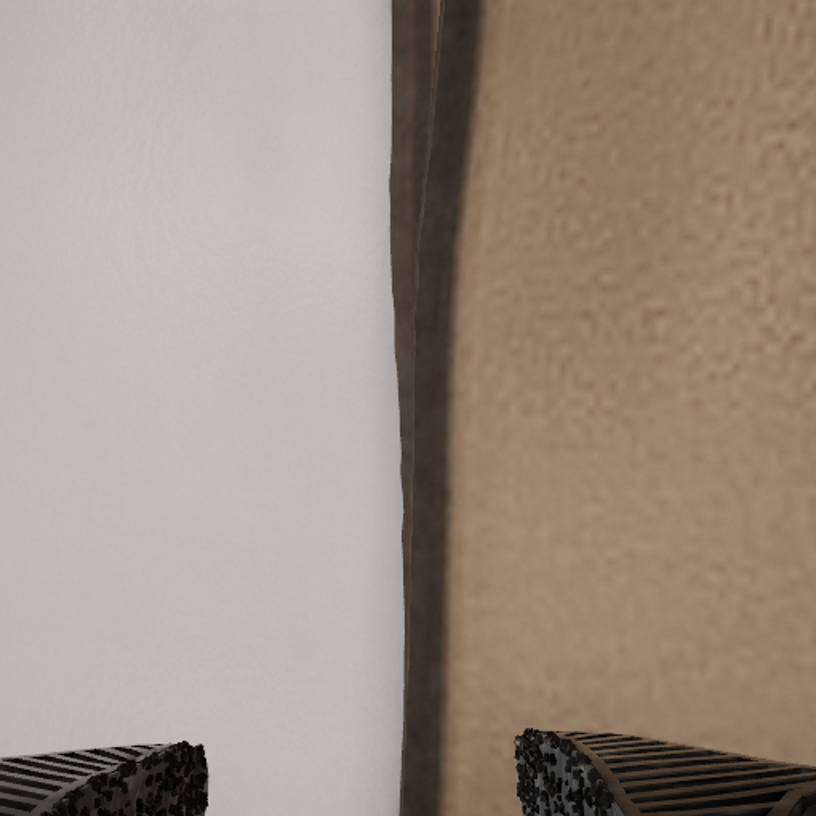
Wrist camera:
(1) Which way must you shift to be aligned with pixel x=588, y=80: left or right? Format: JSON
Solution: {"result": "right"}
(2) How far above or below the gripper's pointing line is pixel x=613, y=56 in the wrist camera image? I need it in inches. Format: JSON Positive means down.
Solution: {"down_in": -4.2}
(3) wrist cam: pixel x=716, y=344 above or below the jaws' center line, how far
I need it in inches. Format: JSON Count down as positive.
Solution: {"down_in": -2.2}
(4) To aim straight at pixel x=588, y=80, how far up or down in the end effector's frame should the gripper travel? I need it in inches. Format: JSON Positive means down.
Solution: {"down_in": -4.1}
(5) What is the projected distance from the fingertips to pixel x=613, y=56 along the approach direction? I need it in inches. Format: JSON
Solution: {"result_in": 1.9}
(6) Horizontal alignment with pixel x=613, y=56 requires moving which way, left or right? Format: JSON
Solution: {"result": "right"}
